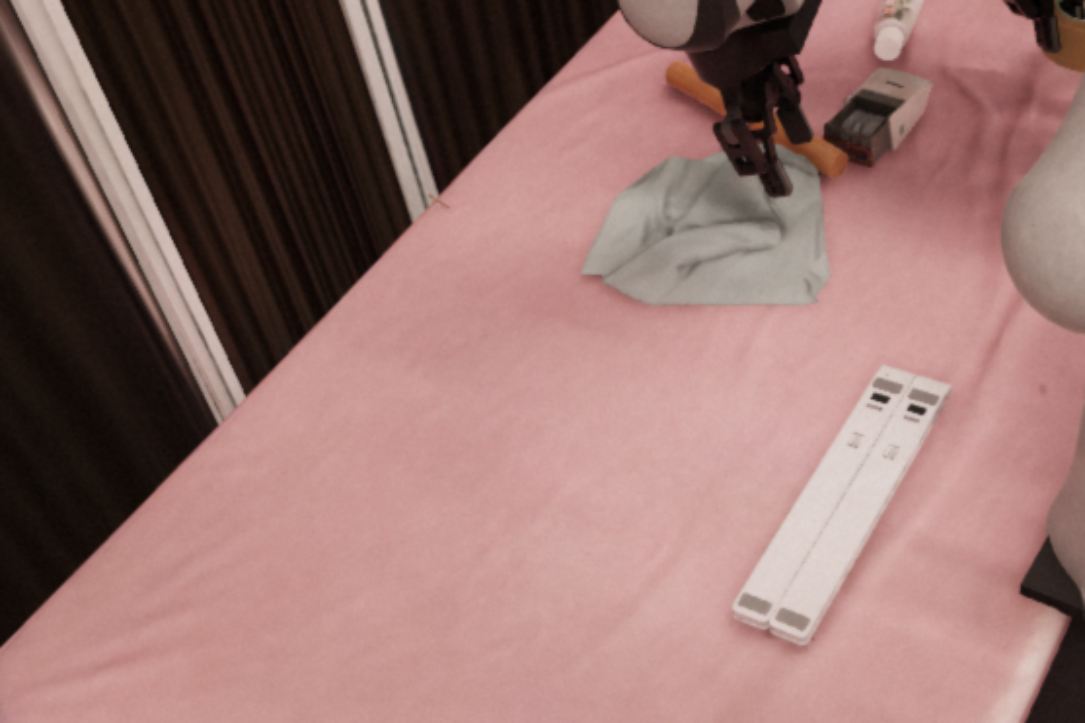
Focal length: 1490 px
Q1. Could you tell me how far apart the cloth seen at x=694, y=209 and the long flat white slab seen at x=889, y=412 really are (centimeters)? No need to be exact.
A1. Around 30 cm.

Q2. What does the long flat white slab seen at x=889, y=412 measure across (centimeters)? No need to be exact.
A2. Around 6 cm.

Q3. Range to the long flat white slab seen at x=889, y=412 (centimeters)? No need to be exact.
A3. Around 120 cm.

